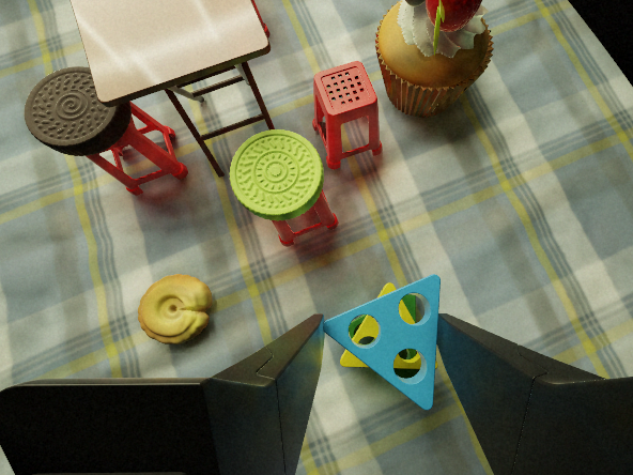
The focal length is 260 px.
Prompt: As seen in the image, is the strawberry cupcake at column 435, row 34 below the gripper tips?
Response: No

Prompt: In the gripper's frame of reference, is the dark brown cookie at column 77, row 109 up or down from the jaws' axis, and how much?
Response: Up: 9.2 cm

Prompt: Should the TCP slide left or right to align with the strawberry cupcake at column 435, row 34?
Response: Right

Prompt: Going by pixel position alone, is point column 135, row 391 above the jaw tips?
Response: No

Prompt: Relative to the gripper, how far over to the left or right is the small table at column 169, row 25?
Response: Left: 8.5 cm

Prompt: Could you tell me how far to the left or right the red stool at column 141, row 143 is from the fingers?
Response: Left: 12.5 cm

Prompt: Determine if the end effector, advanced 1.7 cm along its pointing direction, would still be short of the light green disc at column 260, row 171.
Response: Yes

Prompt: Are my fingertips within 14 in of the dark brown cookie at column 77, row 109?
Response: Yes

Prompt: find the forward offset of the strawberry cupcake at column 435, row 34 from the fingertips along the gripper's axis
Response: Approx. 4.9 cm

